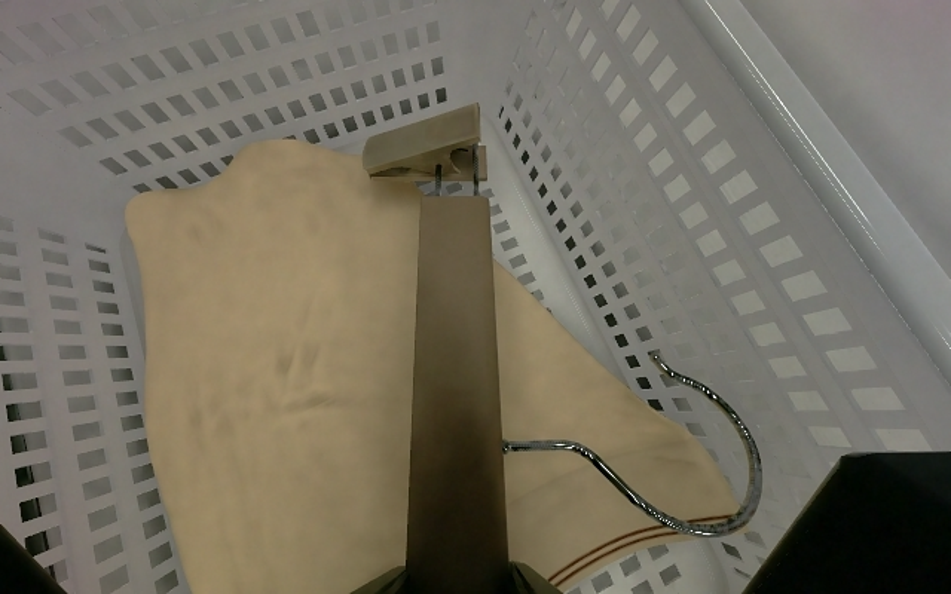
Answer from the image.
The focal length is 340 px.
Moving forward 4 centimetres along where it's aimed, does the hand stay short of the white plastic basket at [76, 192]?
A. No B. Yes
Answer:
B
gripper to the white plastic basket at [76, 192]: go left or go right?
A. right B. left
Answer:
B
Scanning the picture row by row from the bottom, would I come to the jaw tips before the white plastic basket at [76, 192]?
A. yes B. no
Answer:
A
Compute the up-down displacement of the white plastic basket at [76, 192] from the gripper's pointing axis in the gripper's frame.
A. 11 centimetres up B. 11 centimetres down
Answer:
A
